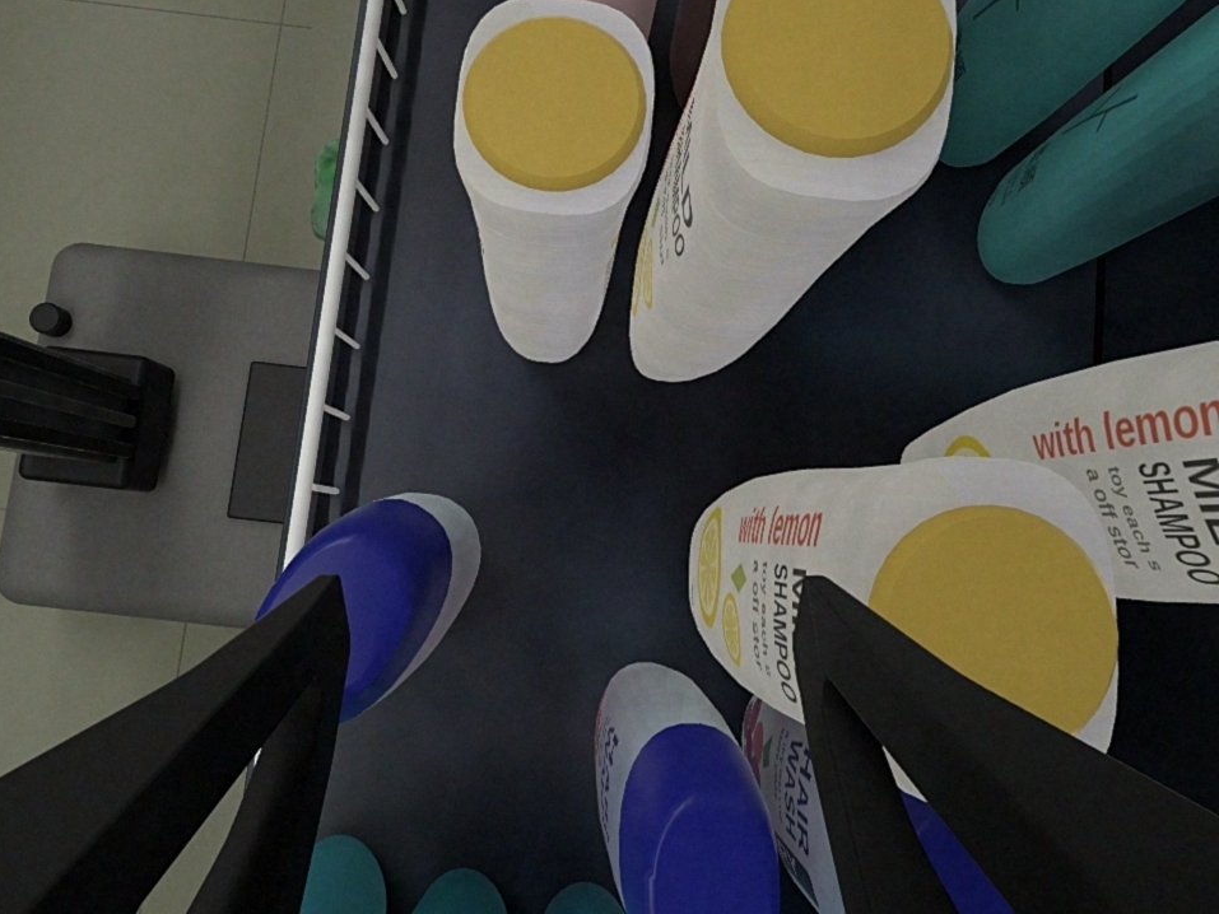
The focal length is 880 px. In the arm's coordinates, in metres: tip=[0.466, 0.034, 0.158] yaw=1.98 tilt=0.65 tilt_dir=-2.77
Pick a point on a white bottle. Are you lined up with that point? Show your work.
White bottle: at (540, 318)
Going straight down, the gripper lands at: (552, 557)
Offset right in the picture ≈ -0.005 m
Offset up in the picture ≈ 0.074 m
Picture right, in the arm's axes = (cos(yaw), sin(yaw)) = (cos(1.98), sin(1.98)) = (-0.398, 0.917)
Picture up, in the arm's axes = (-sin(yaw), cos(yaw)) = (-0.917, -0.398)
Move = offset right × picture right + offset up × picture up = -0.005 × (-0.398, 0.917) + 0.074 × (-0.917, -0.398) = (-0.066, -0.034) m
Target = tip + move = (0.466, 0.034) + (-0.066, -0.034) = (0.400, 0.000) m
Length of the move = √((-0.066)² + (-0.034)²) = 0.074 m
Lined up (within 0.02 m)? 0.074 ≥ 0.02, so no
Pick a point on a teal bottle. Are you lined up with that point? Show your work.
Teal bottle: at (1172, 164)
Going straight down, the gripper lands at: (552, 557)
Offset right in the picture ≈ 0.183 m
Offset up in the picture ≈ 0.119 m
Picture right, in the arm's axes = (cos(yaw), sin(yaw)) = (cos(1.98), sin(1.98)) = (-0.398, 0.917)
Picture up, in the arm's axes = (-sin(yaw), cos(yaw)) = (-0.917, -0.398)
Move = offset right × picture right + offset up × picture up = 0.183 × (-0.398, 0.917) + 0.119 × (-0.917, -0.398) = (-0.182, 0.120) m
Target = tip + move = (0.466, 0.034) + (-0.182, 0.120) = (0.284, 0.154) m
Length of the move = √((-0.182)² + 0.120²) = 0.218 m
Lined up (within 0.02 m)? 0.218 ≥ 0.02, so no
